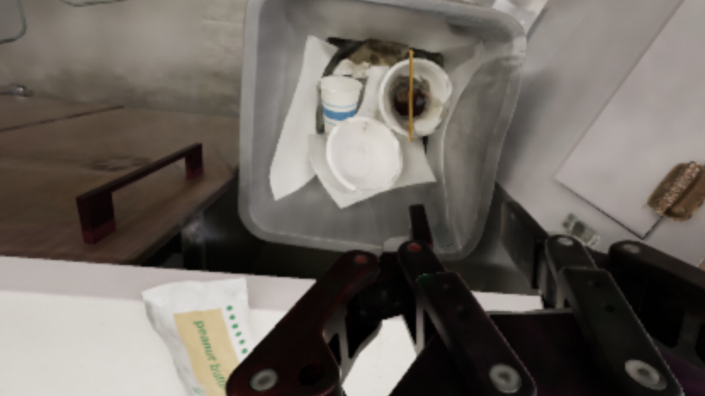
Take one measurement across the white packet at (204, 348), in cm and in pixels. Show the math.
Actual size ≈ 6.0 cm
Edge pixels: (171, 355), (256, 338)
Apparent size = √((256 − 171)² + (355 − 338)²) = 87 px
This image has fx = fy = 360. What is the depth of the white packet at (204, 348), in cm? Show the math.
Distance = focal length × actual size / apparent size = 360 × 6.0 / 87 = 24.8 cm
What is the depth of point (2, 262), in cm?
26.1
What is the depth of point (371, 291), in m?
0.113
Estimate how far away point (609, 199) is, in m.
0.386
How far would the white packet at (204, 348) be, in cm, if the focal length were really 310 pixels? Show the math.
Distance = focal length × actual size / apparent size = 310 × 6.0 / 87 = 21.4 cm
